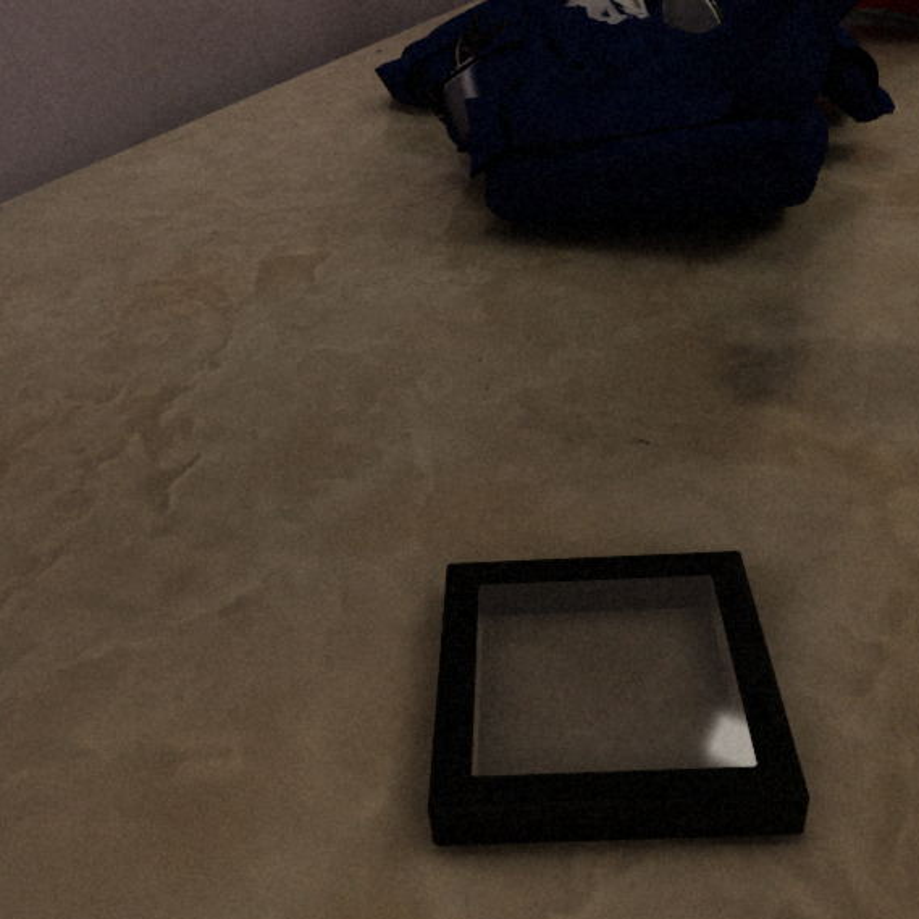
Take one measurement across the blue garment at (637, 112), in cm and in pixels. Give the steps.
Physical size ≈ 20.8 cm
Opposite edges: (432, 112), (893, 112)
Size in pixels = 893 - 432 = 461 px
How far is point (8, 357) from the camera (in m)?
0.369
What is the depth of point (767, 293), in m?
0.372
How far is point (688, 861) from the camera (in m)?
0.187
